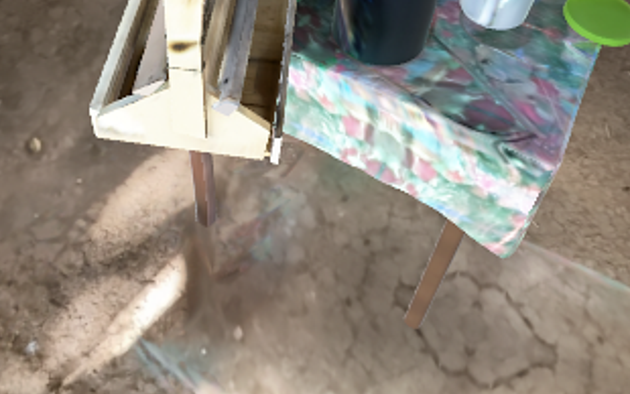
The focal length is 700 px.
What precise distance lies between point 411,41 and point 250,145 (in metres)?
0.380

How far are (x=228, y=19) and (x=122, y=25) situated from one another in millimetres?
149

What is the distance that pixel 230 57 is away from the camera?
79.1 centimetres

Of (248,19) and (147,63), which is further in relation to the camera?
(248,19)

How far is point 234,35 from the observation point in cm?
81.2

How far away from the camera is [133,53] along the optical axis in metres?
0.899

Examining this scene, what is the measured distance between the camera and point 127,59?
0.876m

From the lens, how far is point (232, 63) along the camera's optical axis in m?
0.782

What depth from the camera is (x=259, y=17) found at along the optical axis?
96.2 cm

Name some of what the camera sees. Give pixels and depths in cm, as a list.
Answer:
- wooden slatted structure [196,1]: 63.3 cm
- lime green lid [590,19]: 118.7 cm
- black bucket [391,5]: 98.9 cm

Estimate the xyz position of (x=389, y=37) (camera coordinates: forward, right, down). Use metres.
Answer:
(1.040, 0.112, -0.242)

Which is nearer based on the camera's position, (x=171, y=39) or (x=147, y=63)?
(x=171, y=39)

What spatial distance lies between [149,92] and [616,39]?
82.5 cm

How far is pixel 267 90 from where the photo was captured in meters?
0.884

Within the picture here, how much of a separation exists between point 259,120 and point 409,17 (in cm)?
35.2

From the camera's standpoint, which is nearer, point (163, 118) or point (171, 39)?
point (171, 39)

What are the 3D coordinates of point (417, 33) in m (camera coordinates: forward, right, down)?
(1.053, 0.157, -0.252)

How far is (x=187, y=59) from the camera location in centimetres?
69.3
